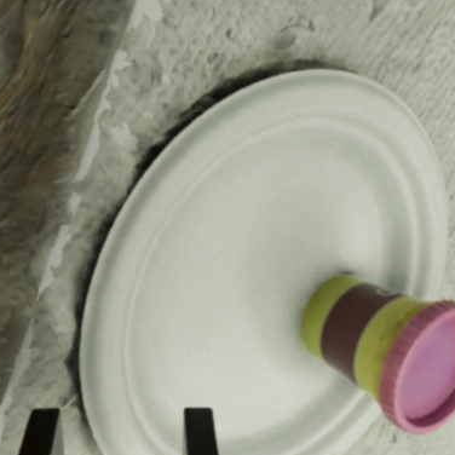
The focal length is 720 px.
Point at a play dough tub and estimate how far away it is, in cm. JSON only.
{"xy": [375, 312], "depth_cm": 26.7}
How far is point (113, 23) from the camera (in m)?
0.209
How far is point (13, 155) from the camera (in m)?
0.234
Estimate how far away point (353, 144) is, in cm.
27.0
